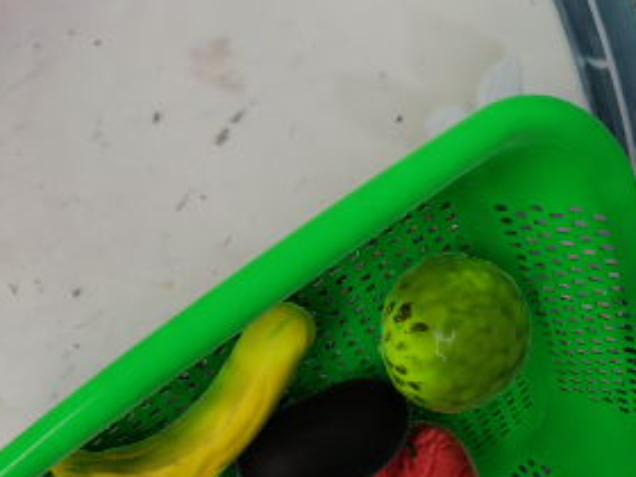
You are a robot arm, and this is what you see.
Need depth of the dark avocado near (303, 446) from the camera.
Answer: 21.6 centimetres
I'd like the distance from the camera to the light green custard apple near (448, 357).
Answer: 21.0 centimetres
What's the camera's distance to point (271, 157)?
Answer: 24.5 centimetres
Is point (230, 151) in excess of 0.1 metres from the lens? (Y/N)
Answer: Y
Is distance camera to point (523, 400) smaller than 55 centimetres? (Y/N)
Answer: Y
